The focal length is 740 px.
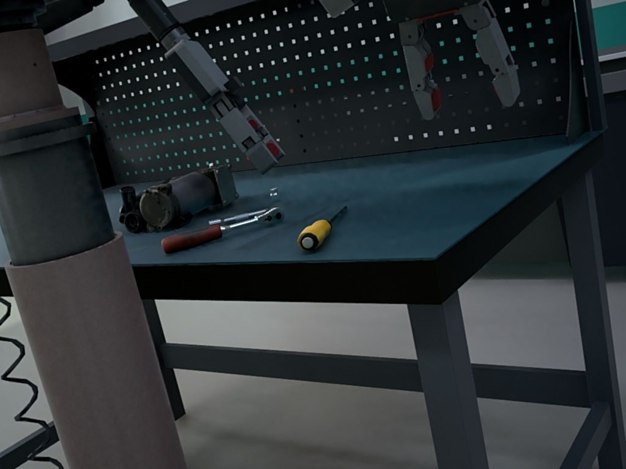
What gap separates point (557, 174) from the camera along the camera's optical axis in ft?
3.994

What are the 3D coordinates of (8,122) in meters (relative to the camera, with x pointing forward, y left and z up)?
(0.894, 0.367, 0.135)

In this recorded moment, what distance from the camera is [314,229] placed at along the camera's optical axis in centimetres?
98.0

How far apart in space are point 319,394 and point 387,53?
1182 mm

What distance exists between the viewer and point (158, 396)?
1027 mm

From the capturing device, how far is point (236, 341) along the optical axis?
3.001 m

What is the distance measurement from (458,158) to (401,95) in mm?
264

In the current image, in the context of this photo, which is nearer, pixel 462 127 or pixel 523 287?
pixel 462 127

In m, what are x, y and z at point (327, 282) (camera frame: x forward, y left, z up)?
(0.935, -0.019, -0.061)

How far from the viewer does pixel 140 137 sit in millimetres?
2154

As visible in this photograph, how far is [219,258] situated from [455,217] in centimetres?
33.5

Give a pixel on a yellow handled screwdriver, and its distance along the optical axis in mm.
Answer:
(311,236), 965 mm

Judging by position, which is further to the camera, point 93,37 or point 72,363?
point 93,37

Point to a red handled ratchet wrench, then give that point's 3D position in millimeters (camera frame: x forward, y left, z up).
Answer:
[211, 234], at (1161, 158, 0)

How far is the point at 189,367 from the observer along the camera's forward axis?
2.309 meters

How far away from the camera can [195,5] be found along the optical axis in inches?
62.96

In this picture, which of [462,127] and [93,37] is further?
[93,37]

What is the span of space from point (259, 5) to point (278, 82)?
0.185 m

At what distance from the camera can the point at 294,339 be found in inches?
113.72
